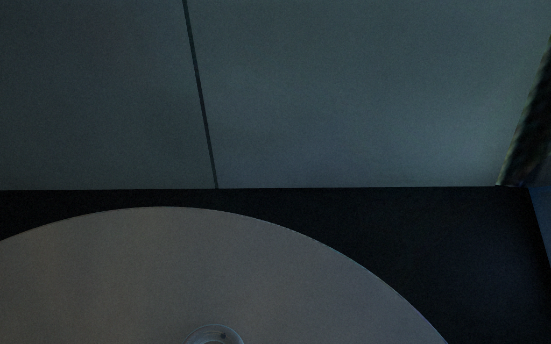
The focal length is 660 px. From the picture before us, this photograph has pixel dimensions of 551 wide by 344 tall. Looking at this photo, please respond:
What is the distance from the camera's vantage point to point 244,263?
0.907 meters

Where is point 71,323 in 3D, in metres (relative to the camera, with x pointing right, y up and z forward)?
(-0.265, -0.197, 0.857)

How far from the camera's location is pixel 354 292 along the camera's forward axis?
0.874 m

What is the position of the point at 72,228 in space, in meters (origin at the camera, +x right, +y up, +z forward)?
(-0.293, -0.082, 0.952)

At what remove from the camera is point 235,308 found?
864 mm

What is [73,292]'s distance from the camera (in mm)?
887

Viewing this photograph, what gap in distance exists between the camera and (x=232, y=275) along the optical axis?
2.937 ft

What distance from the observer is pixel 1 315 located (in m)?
0.868

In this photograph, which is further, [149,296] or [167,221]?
[167,221]

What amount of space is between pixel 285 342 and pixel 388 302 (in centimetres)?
14.6

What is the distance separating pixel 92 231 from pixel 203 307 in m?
0.207

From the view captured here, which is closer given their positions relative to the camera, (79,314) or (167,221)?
(79,314)

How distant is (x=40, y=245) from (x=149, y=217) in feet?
0.514

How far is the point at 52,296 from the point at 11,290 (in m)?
0.059

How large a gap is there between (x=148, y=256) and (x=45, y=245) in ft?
0.495

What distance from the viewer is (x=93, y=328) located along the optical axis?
2.796 feet

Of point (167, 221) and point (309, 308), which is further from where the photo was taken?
point (167, 221)

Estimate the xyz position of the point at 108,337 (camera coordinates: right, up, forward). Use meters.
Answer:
(-0.213, -0.212, 0.844)

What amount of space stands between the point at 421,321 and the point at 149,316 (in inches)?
13.82

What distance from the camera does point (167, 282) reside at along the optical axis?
2.923 feet

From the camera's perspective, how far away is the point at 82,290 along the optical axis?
34.95 inches
